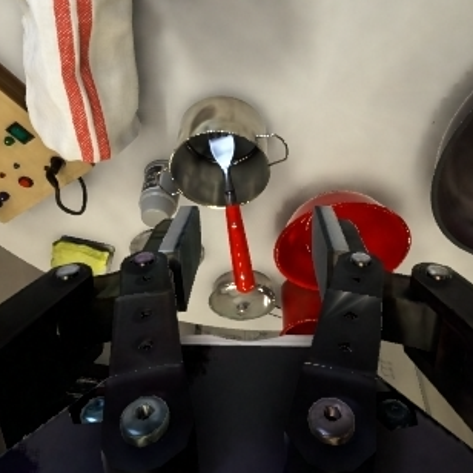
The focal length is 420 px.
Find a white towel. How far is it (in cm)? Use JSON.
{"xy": [88, 52], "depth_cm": 31.9}
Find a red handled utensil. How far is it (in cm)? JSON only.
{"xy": [221, 157], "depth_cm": 41.9}
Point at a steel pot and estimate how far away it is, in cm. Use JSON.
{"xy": [189, 162], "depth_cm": 44.4}
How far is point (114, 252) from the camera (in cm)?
56.5
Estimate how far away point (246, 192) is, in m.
0.426
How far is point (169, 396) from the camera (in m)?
0.062
